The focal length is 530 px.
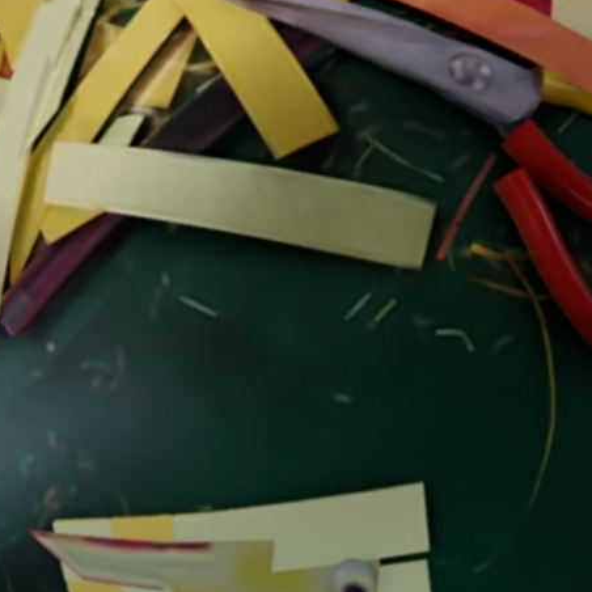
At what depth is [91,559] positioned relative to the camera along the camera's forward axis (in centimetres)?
13.1

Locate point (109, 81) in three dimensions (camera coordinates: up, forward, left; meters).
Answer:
(0.067, 0.149, 0.057)

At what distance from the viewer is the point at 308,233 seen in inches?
5.42

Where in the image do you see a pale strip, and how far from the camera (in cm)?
(250, 203), 13.8 cm

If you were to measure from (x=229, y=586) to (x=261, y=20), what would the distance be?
15.9cm

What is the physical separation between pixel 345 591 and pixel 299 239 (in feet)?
0.30

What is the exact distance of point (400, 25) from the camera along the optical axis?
14.0 cm

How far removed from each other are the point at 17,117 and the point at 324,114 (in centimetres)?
9.7

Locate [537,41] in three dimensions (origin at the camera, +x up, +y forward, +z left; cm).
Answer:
(7.7, 13.2, -6.7)

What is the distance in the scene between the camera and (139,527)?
132 mm

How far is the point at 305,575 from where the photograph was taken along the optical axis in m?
0.13

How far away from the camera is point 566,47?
5.15 inches

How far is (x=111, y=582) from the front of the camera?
0.13m

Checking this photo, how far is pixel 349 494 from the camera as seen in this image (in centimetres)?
13.0

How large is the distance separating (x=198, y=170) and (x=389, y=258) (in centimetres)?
5.5
